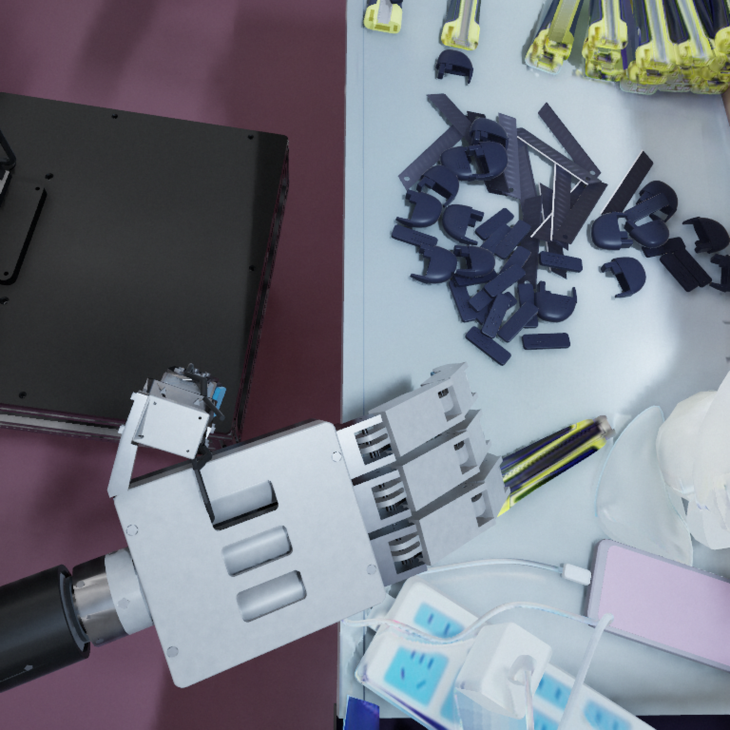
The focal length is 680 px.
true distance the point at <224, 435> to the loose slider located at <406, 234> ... 447 millimetres
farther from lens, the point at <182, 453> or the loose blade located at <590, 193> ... the loose blade located at <590, 193>
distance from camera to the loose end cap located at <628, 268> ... 612 millimetres
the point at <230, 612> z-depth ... 337 millimetres
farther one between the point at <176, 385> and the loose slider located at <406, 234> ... the loose slider located at <406, 234>
